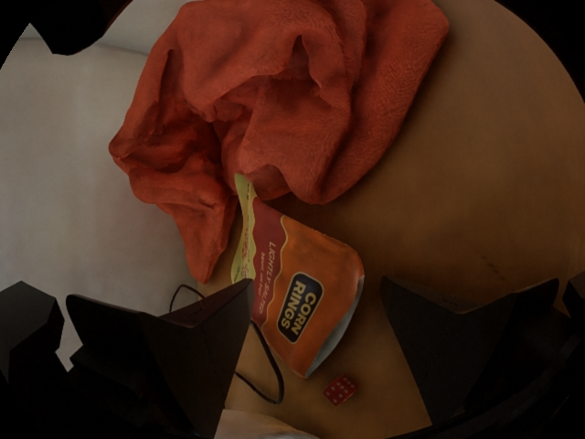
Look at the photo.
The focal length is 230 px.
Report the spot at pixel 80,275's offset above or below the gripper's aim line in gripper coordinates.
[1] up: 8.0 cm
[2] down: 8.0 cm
2
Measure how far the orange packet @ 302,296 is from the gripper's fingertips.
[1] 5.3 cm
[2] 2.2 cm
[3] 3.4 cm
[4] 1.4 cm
3
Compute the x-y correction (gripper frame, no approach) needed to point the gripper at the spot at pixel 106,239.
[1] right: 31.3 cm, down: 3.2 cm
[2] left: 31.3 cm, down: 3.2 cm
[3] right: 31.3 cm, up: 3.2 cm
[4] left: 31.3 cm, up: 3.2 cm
2
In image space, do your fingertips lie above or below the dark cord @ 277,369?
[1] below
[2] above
2
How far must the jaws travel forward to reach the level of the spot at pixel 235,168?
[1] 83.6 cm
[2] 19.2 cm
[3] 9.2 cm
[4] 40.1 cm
3
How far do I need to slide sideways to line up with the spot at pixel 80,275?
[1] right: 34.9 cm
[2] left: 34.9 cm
2
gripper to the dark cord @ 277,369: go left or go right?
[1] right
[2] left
2
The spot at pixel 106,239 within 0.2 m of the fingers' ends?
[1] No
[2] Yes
1
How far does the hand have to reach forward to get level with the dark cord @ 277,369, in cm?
1.2 cm
